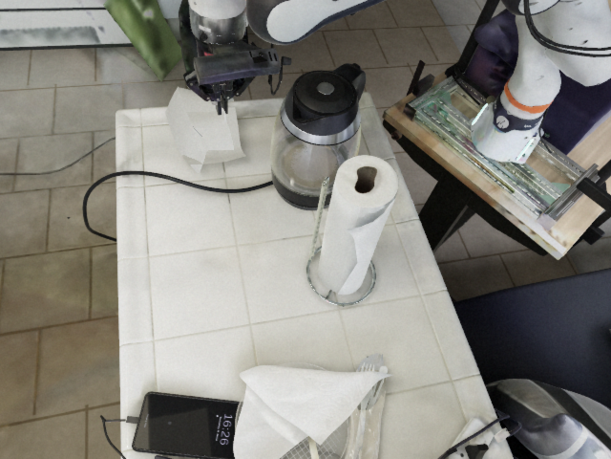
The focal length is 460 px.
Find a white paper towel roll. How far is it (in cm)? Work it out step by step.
Pixel: (345, 232)
Edge pixels: (327, 213), (380, 234)
Size in pixels = sqrt((380 - 327)^2 + (234 - 213)^2) = 57 px
Actual size: about 8.3 cm
Distance from the camera = focal length * actual size / size in pixels = 460 * 8.3 / 57 = 67.0 cm
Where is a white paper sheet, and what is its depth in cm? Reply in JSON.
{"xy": [213, 140], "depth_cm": 87.7}
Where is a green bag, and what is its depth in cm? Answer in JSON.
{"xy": [136, 19], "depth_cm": 210.3}
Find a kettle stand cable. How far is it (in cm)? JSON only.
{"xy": [89, 228], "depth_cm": 101.4}
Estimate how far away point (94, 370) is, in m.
1.582
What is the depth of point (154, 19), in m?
2.200
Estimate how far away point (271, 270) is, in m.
0.822
